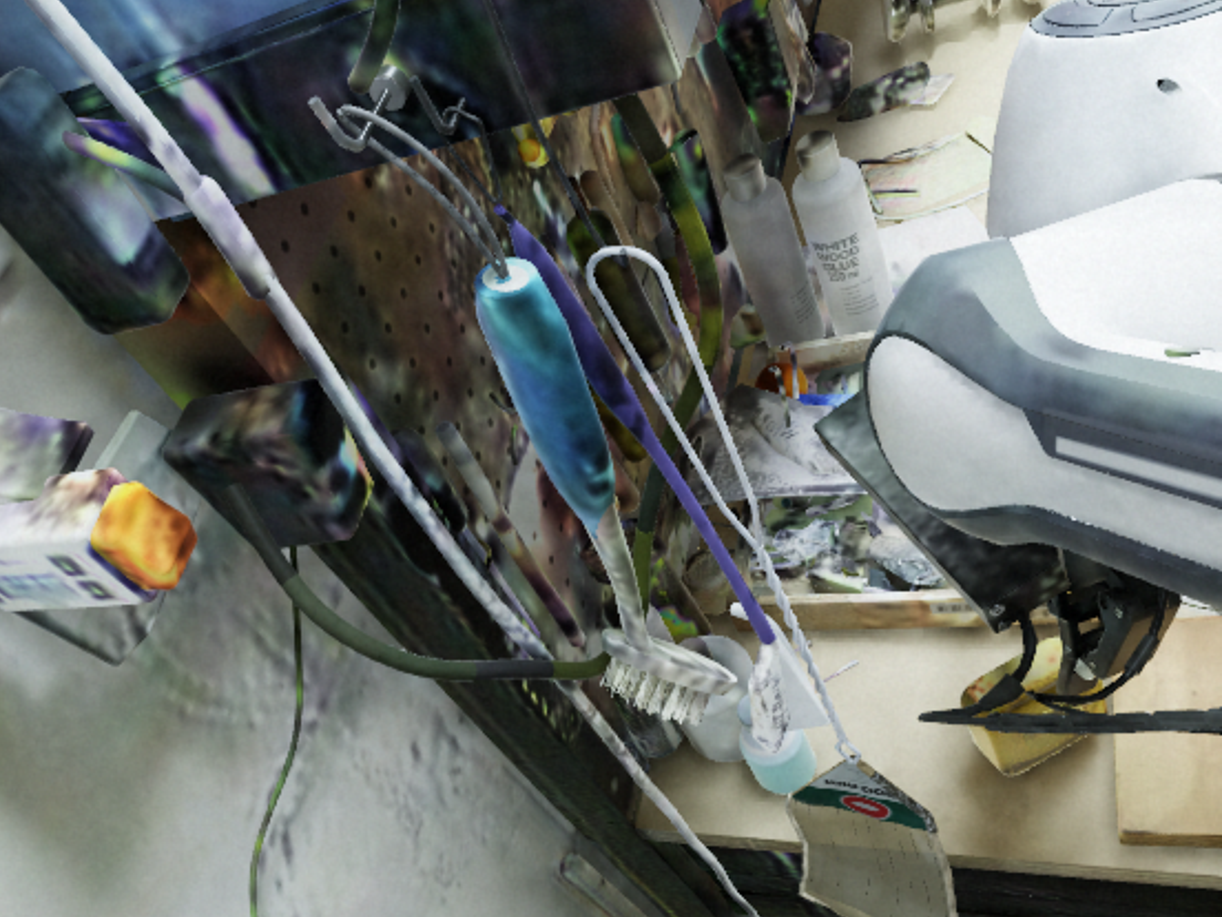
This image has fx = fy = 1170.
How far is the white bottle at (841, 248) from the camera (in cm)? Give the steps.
Actual size ≈ 5.1 cm
Opposite edges: (812, 258), (879, 237)
Size in the image = √((879 - 812)² + (258 - 237)²) = 70 px
Distance = focal length · actual size / size in the image = 1170 · 5.1 / 70 = 85.2 cm
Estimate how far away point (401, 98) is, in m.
0.352
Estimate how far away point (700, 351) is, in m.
0.457
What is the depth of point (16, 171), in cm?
38.5
